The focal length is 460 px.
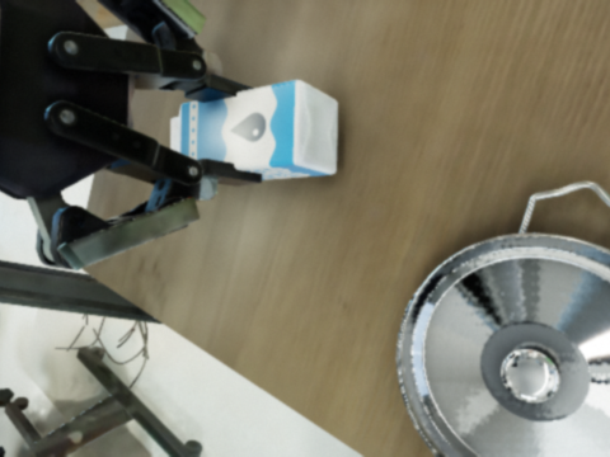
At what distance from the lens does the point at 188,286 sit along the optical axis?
0.309m

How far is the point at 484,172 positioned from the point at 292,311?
4.98 inches

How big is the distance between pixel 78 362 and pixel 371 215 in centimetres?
162.3

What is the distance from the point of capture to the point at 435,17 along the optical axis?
0.225 metres

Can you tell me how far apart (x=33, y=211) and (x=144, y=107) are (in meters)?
0.192

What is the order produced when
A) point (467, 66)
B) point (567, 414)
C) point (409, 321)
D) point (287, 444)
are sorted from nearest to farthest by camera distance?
point (567, 414) < point (409, 321) < point (467, 66) < point (287, 444)

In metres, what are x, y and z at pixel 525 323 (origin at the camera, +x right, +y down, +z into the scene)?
(0.080, 0.034, 0.167)

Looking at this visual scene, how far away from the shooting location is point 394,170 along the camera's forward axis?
0.233 meters

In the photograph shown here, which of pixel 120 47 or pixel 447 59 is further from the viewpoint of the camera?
pixel 447 59

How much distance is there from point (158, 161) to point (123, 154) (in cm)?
1.7

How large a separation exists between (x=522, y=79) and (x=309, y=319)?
15.8cm

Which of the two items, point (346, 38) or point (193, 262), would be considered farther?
point (193, 262)

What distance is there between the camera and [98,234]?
0.559ft

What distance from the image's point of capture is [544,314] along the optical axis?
0.165 m

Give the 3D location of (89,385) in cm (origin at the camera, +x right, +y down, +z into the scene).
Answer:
(-72.4, 52.7, 152.1)

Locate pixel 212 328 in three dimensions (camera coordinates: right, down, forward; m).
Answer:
(-0.060, 0.065, 0.295)

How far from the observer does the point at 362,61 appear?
0.245 m

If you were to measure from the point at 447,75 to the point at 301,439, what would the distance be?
103.4 cm

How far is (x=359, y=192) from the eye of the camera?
24.3 centimetres

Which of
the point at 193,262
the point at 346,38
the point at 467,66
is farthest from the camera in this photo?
the point at 193,262

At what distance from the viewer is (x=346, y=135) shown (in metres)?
0.249

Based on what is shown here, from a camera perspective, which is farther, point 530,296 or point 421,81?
point 421,81

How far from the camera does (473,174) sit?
212mm
